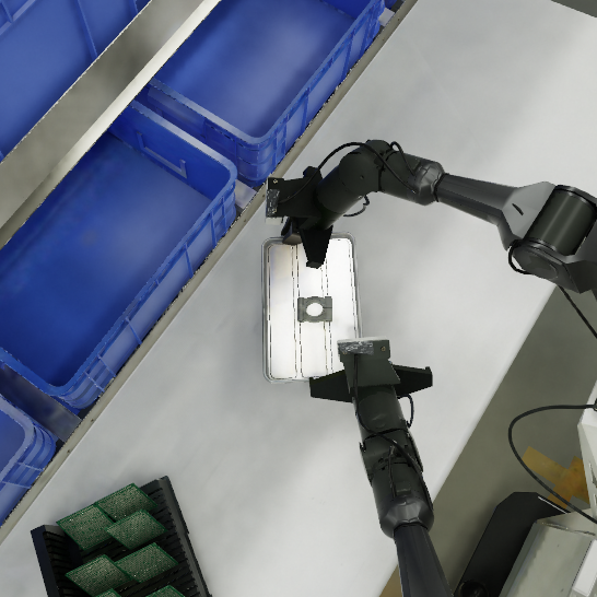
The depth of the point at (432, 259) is 122.6 centimeters.
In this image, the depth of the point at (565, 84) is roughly 133.9 centimeters.
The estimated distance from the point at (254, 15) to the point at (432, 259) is 59.3 centimeters.
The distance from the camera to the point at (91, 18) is 67.5 centimeters.
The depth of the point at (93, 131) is 78.7 centimeters.
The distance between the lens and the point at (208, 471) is 112.1 centimeters.
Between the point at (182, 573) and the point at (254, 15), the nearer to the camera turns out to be the point at (182, 573).
